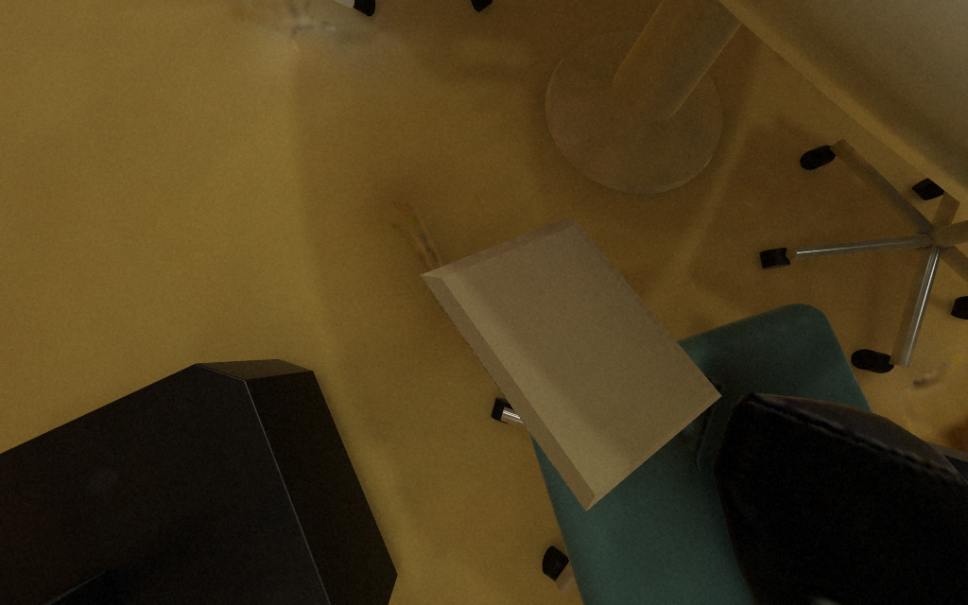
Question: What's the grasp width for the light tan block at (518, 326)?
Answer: 3.5 inches

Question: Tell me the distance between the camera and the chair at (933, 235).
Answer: 27.1 inches

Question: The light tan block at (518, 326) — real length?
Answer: 5.3 inches

